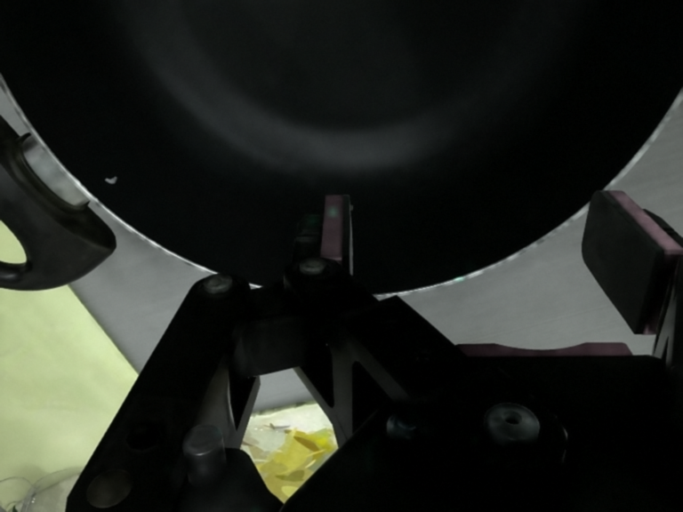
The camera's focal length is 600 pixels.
* **shallower of the spot at column 489, row 394 and the spot at column 486, row 81:** spot at column 489, row 394
* **shallower of the spot at column 541, row 255 and the spot at column 379, row 268:** spot at column 379, row 268
* **depth at the spot at column 363, row 33 (cm):** 29.4
* **the spot at column 228, row 268 range from camera (cm):** 26.1
* **the spot at column 503, row 33 distance from viewpoint (cm):** 29.3
